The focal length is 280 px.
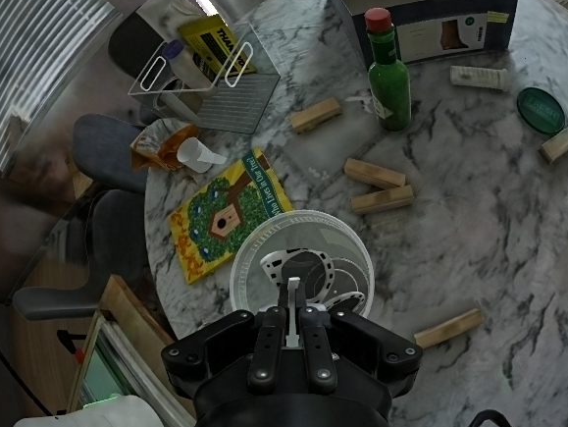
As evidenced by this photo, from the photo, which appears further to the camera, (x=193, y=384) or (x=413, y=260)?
(x=413, y=260)

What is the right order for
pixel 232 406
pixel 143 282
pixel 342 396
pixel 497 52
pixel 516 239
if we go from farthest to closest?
1. pixel 143 282
2. pixel 497 52
3. pixel 516 239
4. pixel 342 396
5. pixel 232 406

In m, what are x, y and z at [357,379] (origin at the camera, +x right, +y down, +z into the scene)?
(0.031, 0.071, 0.102)

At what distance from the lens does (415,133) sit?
0.338 m

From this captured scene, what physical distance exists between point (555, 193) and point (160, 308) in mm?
1602

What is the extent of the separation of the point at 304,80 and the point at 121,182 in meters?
0.595

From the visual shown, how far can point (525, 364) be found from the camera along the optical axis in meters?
0.199

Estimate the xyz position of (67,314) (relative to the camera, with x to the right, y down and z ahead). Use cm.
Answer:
(-59.1, 26.7, 56.7)

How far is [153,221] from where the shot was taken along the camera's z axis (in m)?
0.480

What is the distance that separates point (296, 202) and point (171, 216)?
22.5 centimetres

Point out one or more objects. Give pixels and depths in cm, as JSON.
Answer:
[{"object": "snack bag", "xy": [152, 151], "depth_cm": 42.3}, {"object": "clear box", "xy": [211, 110], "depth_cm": 40.3}, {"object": "wooden block", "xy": [321, 113], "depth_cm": 38.7}, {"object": "green bottle", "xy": [396, 93], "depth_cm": 27.7}, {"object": "white tube", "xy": [481, 74], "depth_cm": 29.2}, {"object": "yellow book", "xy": [212, 229], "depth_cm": 40.9}]

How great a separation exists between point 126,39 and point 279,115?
1262 mm

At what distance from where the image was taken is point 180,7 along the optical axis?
1.084ft

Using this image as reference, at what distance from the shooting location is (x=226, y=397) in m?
0.094

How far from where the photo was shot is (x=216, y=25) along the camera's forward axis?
0.376 m

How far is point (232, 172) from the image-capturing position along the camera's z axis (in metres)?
0.427

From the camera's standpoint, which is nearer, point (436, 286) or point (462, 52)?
point (436, 286)

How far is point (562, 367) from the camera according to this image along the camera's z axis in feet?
0.567
